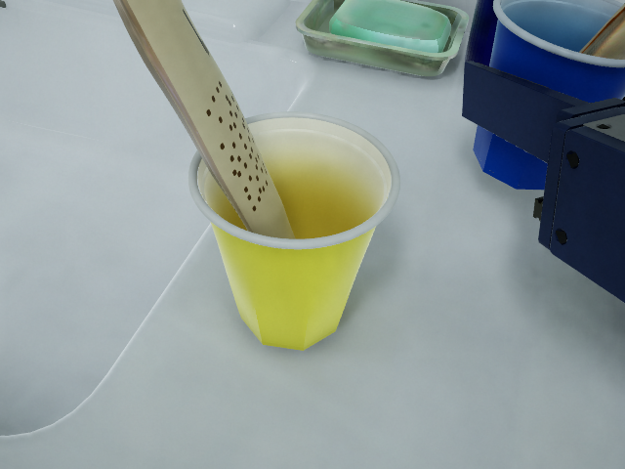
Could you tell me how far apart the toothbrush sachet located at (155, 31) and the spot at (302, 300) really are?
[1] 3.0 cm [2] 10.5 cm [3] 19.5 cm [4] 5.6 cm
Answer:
[2] 10.5 cm
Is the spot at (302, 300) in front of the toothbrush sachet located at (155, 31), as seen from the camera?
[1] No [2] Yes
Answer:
[1] No
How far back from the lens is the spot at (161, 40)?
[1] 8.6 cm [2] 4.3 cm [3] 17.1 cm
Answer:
[3] 17.1 cm
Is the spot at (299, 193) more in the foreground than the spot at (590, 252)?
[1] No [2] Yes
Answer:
[1] No
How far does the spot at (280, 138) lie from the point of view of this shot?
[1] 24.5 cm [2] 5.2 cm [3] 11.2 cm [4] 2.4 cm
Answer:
[1] 24.5 cm
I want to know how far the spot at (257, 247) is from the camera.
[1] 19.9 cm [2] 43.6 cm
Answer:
[1] 19.9 cm
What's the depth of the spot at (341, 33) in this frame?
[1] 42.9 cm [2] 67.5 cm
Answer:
[1] 42.9 cm
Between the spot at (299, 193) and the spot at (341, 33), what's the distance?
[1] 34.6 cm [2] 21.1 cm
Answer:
[2] 21.1 cm
